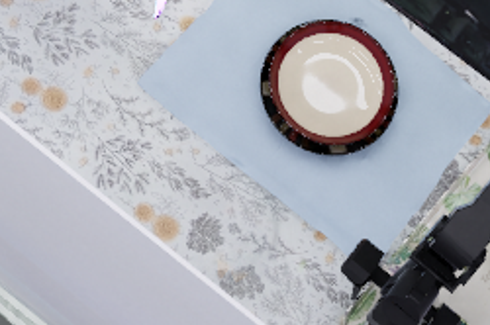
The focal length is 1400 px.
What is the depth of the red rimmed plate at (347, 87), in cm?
228.1
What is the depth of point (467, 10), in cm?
237.5
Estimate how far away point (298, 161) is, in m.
2.223
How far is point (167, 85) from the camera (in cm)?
221.2
